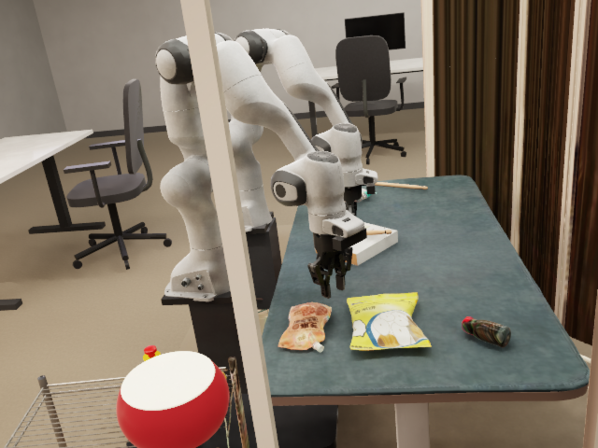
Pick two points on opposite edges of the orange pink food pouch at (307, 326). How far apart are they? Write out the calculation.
Real size ~ 9.6 cm
Edges: (288, 322), (324, 331)
Apparent size = sqrt((324 - 288)**2 + (331 - 322)**2) = 37 px
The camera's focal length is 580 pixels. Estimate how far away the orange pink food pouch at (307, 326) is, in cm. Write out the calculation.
Distance from the camera = focal length * real size / apparent size = 580 * 9.6 / 37 = 150.5 cm
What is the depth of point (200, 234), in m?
1.574
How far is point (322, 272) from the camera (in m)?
1.368
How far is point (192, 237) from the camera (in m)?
1.591
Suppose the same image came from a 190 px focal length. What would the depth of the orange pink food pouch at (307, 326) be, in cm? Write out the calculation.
Distance from the camera = focal length * real size / apparent size = 190 * 9.6 / 37 = 49.3 cm
